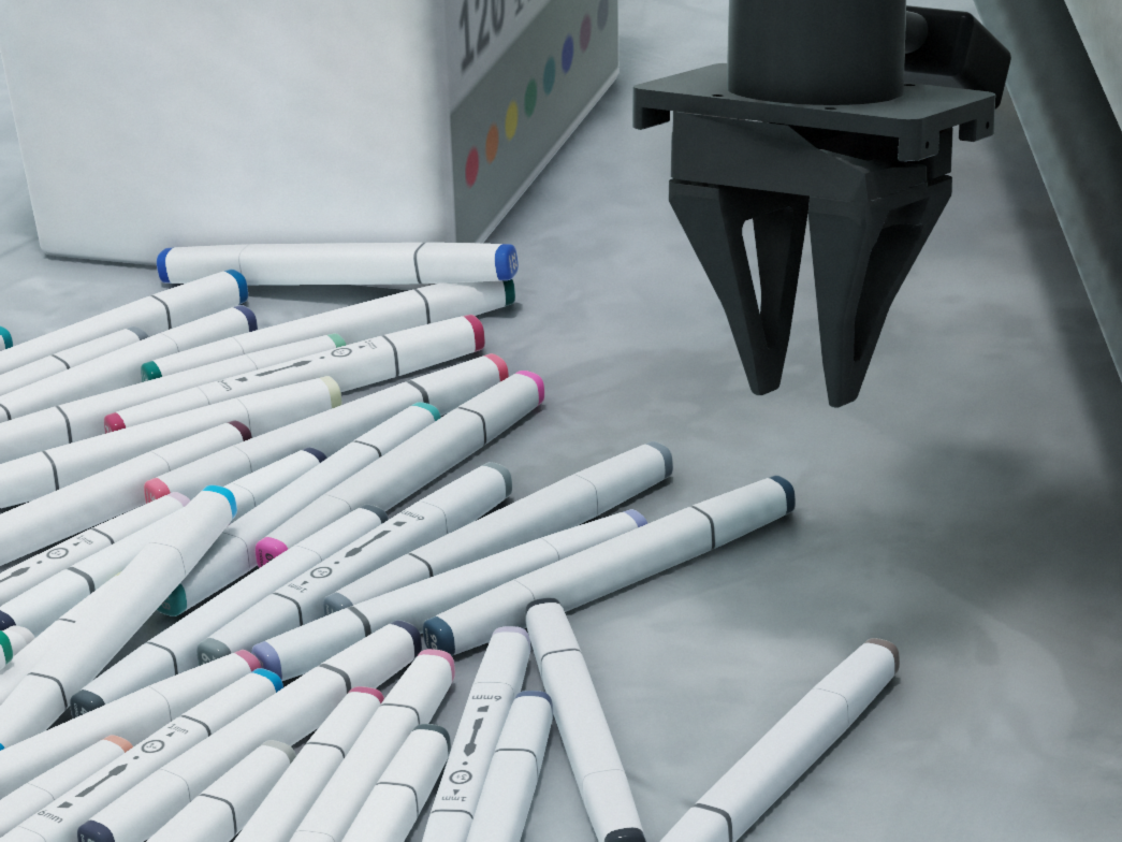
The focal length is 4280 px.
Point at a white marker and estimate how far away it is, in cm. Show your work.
Pixel: (766, 780)
Edge pixels: (784, 716), (821, 753)
Apparent size = √((821 - 784)² + (753 - 716)²) = 52 px
Actual size ≈ 1.7 cm
Depth = focal length × actual size / apparent size = 4280 × 1.7 / 52 = 139.9 cm
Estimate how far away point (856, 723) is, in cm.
140.5
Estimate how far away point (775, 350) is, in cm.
140.1
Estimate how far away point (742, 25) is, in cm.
135.1
